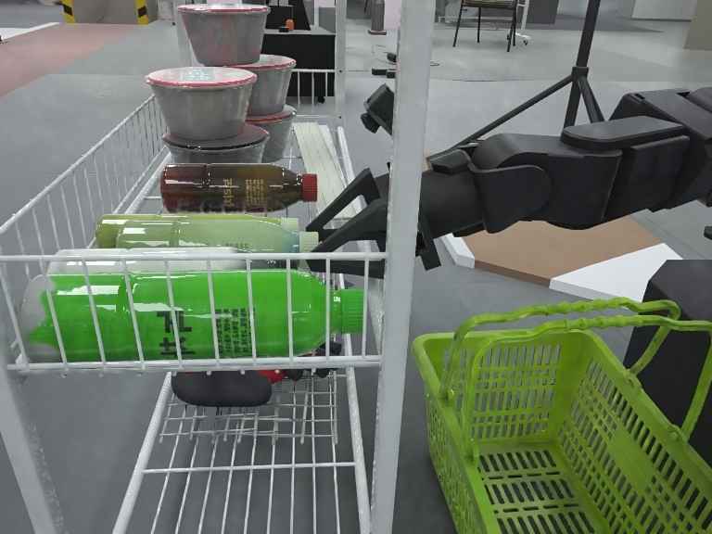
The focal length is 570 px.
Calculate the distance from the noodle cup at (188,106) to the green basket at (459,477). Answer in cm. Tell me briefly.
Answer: My estimate is 50 cm.
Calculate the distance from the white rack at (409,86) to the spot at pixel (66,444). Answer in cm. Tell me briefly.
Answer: My estimate is 77 cm.
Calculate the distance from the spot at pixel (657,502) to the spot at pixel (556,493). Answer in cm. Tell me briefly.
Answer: My estimate is 15 cm.
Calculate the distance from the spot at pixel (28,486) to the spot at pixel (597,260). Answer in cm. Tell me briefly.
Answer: My estimate is 125 cm.
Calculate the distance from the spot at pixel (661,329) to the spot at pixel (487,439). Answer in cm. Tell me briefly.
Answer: My estimate is 30 cm.
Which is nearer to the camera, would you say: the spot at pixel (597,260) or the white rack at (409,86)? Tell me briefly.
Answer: The white rack at (409,86) is closest.
